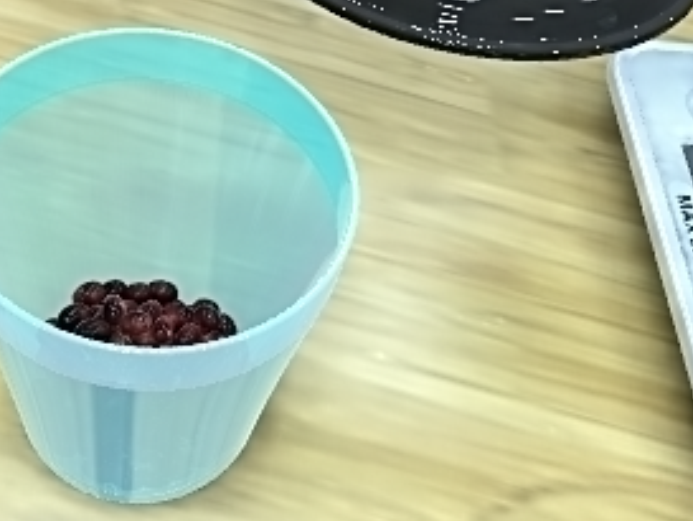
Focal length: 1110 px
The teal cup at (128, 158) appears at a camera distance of 24.0 cm.
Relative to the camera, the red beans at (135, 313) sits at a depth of 25.3 cm.
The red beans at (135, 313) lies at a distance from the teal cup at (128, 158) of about 3.7 cm.
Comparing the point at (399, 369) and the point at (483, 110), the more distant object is the point at (483, 110).
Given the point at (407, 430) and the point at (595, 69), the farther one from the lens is the point at (595, 69).
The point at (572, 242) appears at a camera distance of 31.4 cm.
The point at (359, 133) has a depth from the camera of 32.4 cm.
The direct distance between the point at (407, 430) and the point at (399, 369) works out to 1.7 cm.
